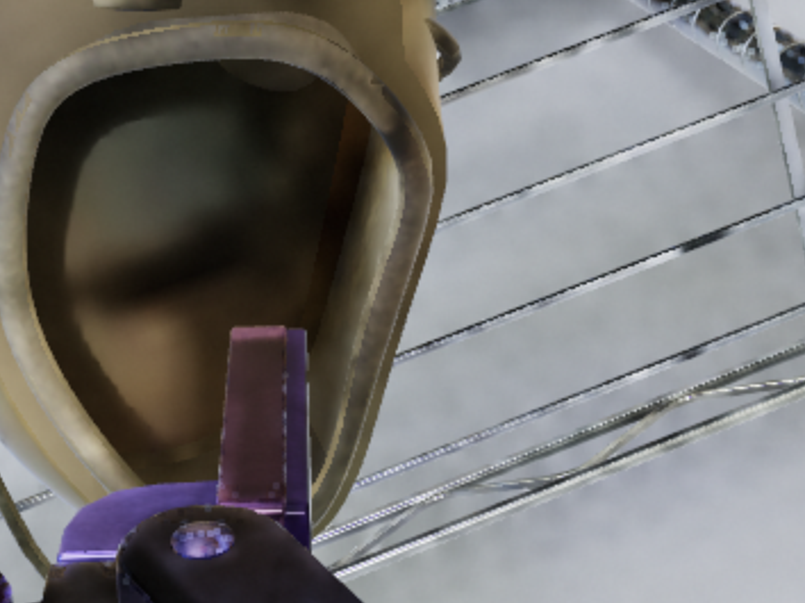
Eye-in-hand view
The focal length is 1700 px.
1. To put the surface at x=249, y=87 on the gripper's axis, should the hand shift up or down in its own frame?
down
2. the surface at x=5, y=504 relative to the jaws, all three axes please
10.7 cm left; 12.6 cm down; 21.6 cm forward
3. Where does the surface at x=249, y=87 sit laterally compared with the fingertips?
4.4 cm left
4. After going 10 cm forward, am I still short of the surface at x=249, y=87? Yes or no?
yes
